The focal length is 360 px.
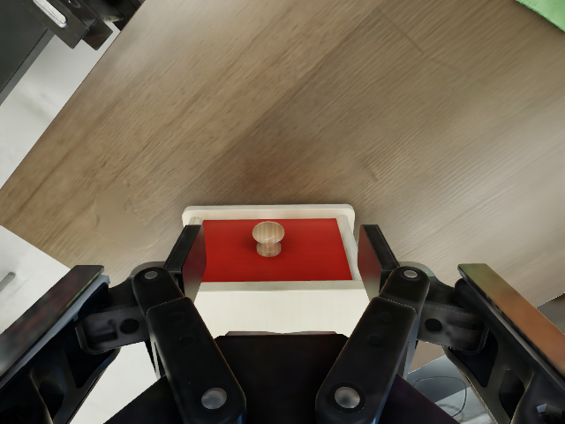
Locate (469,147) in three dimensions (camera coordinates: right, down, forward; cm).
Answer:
(14.9, -5.2, 29.1)

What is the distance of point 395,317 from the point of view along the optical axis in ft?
0.300

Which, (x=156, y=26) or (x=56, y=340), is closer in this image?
(x=56, y=340)

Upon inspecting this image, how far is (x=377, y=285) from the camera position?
0.130 m

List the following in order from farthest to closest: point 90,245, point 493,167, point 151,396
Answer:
point 90,245, point 493,167, point 151,396

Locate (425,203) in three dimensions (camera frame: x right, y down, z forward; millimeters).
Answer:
(124, -7, 317)

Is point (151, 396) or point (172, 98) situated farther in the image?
point (172, 98)

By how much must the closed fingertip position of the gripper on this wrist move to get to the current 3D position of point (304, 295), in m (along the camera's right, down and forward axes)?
(0.013, 0.040, 0.053)

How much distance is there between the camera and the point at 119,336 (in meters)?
0.115

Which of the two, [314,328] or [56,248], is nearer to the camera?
[314,328]

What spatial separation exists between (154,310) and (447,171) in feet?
0.901

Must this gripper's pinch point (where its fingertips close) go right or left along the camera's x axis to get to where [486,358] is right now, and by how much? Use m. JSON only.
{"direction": "right", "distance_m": 0.064}

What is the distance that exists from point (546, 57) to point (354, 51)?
0.448 ft

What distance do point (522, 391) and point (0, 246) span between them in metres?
1.493

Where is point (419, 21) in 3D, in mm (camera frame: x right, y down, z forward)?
(93, -128, 245)

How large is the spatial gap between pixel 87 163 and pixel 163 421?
272mm

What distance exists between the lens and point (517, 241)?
33.9cm

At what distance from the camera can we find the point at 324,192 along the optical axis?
310 millimetres

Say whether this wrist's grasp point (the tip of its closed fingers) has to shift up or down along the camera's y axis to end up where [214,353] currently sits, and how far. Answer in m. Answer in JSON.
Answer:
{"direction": "down", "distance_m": 0.020}

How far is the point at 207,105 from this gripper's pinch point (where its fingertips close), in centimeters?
14.8

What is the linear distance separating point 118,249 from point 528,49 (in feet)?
1.204

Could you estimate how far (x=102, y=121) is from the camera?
27.8 cm

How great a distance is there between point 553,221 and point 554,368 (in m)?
0.312

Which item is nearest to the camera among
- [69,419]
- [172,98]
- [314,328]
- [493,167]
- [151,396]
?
[151,396]

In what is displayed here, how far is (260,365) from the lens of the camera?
0.086 meters

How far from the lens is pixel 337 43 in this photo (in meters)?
0.252

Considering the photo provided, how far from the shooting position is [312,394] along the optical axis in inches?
3.08
